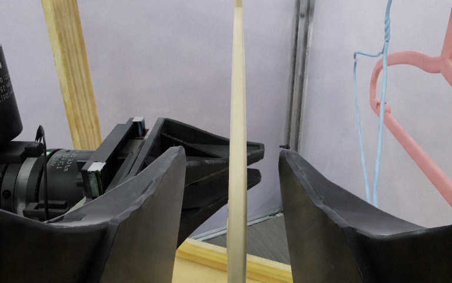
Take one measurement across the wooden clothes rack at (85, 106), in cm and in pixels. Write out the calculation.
Actual size ≈ 4.8 cm
Edge pixels: (57, 77), (89, 70)
Size in pixels = √((89 - 57)² + (77 - 70)²) = 33 px
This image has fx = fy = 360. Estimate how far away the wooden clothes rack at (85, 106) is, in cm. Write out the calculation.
Distance from the camera = focal length · actual size / size in pixels = 360 · 4.8 / 33 = 52.4 cm
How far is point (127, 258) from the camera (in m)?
0.078
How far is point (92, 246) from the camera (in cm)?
6.5
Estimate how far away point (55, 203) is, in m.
0.210
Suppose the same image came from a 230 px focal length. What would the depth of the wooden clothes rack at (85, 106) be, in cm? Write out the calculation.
Distance from the camera = focal length · actual size / size in pixels = 230 · 4.8 / 33 = 33.5 cm
